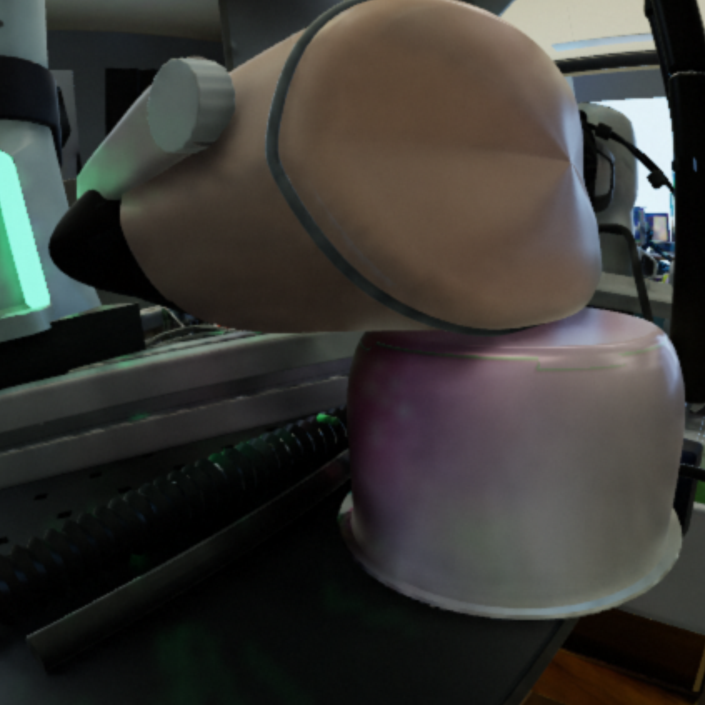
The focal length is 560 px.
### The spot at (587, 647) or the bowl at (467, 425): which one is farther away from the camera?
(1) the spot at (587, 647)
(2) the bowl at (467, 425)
(1) the spot at (587, 647)

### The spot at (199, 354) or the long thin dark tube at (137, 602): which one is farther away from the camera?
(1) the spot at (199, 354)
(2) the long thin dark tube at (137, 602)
(1) the spot at (199, 354)

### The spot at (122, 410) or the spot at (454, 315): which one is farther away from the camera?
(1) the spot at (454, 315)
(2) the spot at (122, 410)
(2) the spot at (122, 410)

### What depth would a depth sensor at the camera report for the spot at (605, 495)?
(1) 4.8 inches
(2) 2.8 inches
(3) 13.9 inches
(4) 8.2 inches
(1) 4.8 inches

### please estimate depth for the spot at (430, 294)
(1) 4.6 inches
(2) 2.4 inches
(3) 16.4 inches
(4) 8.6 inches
(1) 4.6 inches

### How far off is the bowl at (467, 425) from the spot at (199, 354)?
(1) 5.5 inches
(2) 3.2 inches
(1) 5.5 inches

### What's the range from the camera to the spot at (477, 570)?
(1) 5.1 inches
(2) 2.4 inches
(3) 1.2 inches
(1) 5.1 inches

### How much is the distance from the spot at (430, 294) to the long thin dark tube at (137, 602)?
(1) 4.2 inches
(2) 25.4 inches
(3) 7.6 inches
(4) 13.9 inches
(1) 4.2 inches

